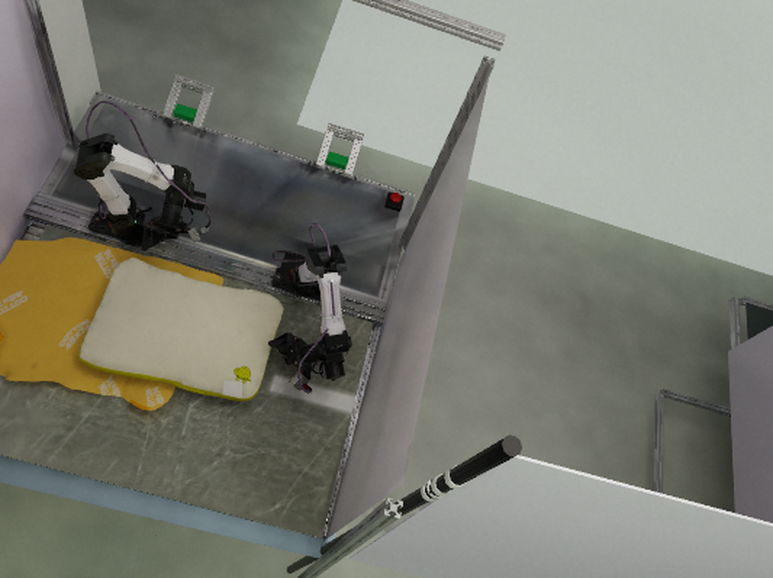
Prompt: Estimate the cream pillow at x=141, y=342's real width, not how big it looks in the image. Report lengths in meters.
Response: Approximately 0.34 metres

Prompt: The cream pillow at x=141, y=342: how long (meters)?
Response: Approximately 0.53 metres

Prompt: How much distance separates the camera from the cream pillow at x=141, y=342 (meters)?
Response: Approximately 2.03 metres

